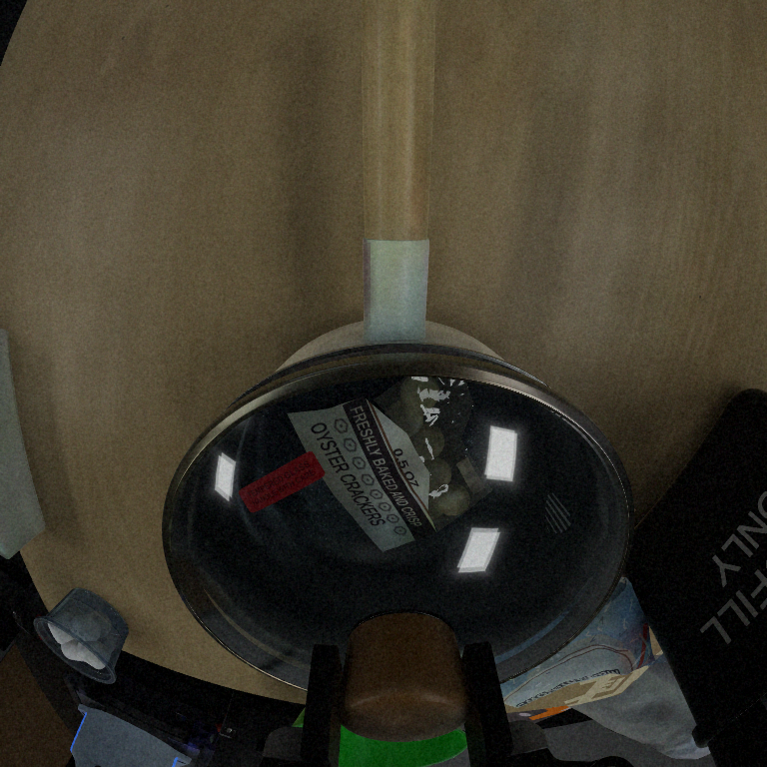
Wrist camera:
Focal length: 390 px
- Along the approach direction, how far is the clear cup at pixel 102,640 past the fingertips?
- ~0.085 m.
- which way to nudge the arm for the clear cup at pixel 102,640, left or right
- Left.
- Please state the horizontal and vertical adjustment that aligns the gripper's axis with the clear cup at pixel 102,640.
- 0.258 m to the left / 0.183 m down.
